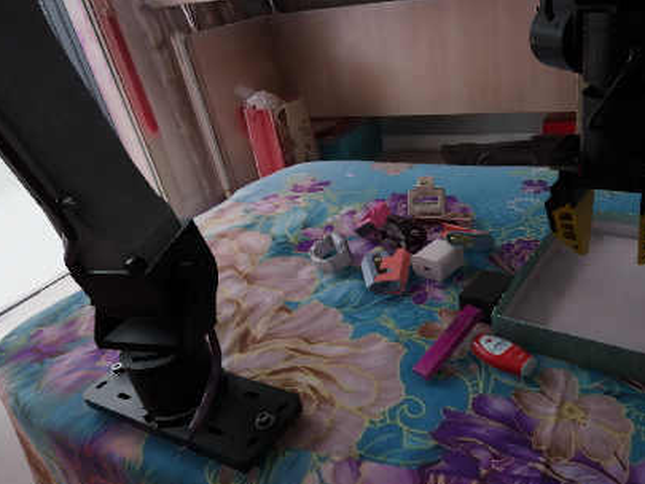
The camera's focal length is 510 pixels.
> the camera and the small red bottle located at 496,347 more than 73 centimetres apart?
No.
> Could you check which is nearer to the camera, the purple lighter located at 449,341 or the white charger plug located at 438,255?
purple lighter
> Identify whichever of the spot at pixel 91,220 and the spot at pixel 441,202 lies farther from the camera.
spot at pixel 441,202
